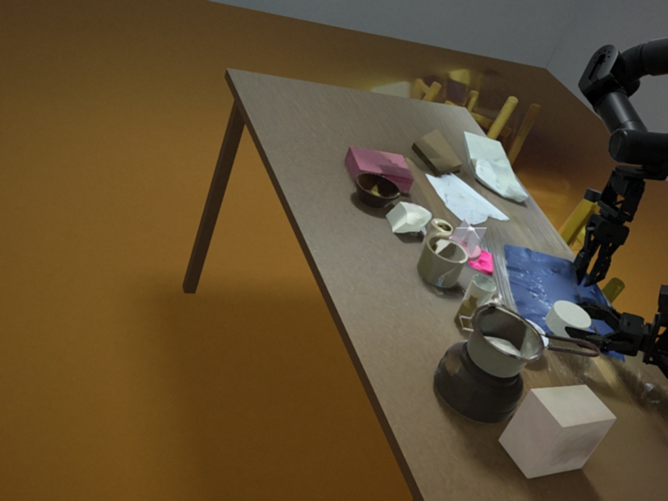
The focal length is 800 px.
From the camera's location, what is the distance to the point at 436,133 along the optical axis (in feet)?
7.843

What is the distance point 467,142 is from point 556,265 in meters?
0.555

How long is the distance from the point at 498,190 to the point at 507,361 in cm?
92.7

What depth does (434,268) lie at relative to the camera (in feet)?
5.732

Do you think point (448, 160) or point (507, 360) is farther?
point (448, 160)

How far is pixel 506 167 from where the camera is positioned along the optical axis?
232.9 centimetres

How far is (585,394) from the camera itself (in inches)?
55.09

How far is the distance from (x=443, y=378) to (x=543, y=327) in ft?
1.349

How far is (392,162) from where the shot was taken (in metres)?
2.080

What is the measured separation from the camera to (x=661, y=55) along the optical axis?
1.858m

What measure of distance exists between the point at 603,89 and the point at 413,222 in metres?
0.557

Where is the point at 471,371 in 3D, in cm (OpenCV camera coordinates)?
(24.3, 21.5, 142.7)

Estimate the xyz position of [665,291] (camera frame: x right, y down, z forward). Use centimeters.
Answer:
(66.0, 8.2, 160.2)

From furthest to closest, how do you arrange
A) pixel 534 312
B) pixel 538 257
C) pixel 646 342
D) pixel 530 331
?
pixel 538 257 → pixel 534 312 → pixel 646 342 → pixel 530 331

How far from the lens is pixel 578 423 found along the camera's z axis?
1.330m

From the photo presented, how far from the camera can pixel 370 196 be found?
6.281 ft

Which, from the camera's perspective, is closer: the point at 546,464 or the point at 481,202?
the point at 546,464
